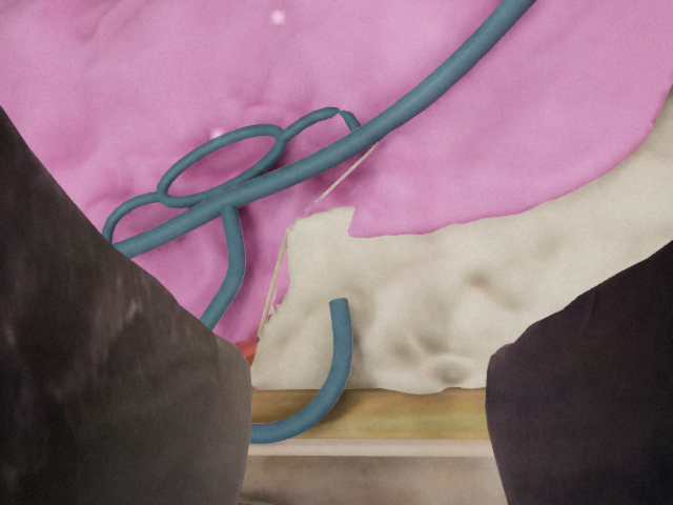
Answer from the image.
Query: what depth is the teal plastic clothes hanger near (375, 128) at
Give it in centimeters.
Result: 24.2 centimeters.
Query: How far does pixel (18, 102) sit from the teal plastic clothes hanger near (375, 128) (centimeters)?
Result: 14.7 centimeters.
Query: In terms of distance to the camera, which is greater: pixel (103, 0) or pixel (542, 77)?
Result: Pixel (103, 0).
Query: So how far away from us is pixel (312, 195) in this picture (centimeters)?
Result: 25.0 centimeters.
